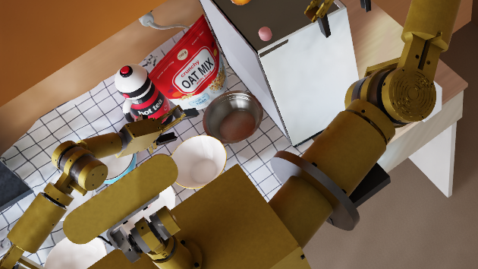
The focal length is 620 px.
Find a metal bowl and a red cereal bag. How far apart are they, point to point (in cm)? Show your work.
Metal bowl: pixel (231, 109), depth ≈ 174.1 cm
Red cereal bag: pixel (207, 78), depth ≈ 171.9 cm
Offset in the image plane ≈ 10.6 cm
Depth offset = 174.1 − 171.9 = 2.2 cm
Straight-line distance = √(offset in the image plane² + depth offset²) = √(10.6² + 2.2²) = 10.8 cm
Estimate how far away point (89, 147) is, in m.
1.31
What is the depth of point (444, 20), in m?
1.03
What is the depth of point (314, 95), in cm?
149.7
